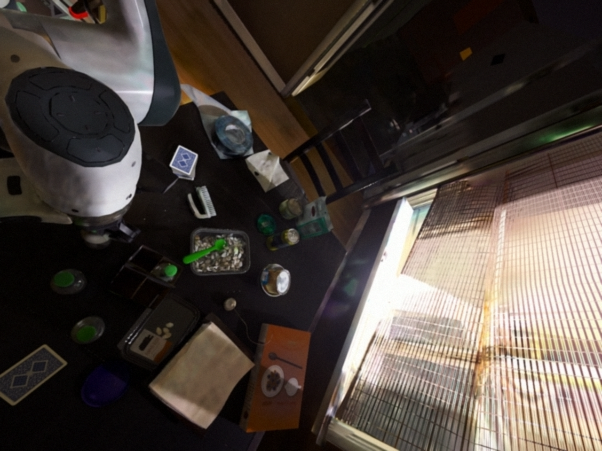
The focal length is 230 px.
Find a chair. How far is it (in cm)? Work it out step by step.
Position in the image: (369, 145)
Endpoints: (322, 129), (351, 193)
Apparent size = √((351 − 322)² + (193 − 129)²) = 70 px
Physical size ≈ 40.1 cm
Distance from the camera = focal length × physical size ÷ apparent size = 230 × 40.1 ÷ 70 = 131.8 cm
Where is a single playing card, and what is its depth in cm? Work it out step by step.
Position in the image: (25, 380)
Endpoints: (19, 361), (38, 386)
Apparent size = √((38 − 19)² + (386 − 361)²) = 31 px
Physical size ≈ 6.4 cm
Distance from the camera = focal length × physical size ÷ apparent size = 230 × 6.4 ÷ 31 = 47.5 cm
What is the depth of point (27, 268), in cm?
49.1
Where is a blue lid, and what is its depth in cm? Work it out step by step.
Position in the image: (99, 382)
Endpoints: (94, 368), (118, 398)
Apparent size = √((118 − 94)² + (398 − 368)²) = 38 px
Physical size ≈ 9.0 cm
Distance from the camera = focal length × physical size ÷ apparent size = 230 × 9.0 ÷ 38 = 54.5 cm
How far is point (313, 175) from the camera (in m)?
1.45
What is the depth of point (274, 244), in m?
0.85
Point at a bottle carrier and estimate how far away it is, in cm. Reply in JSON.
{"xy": [135, 279], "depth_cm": 60.3}
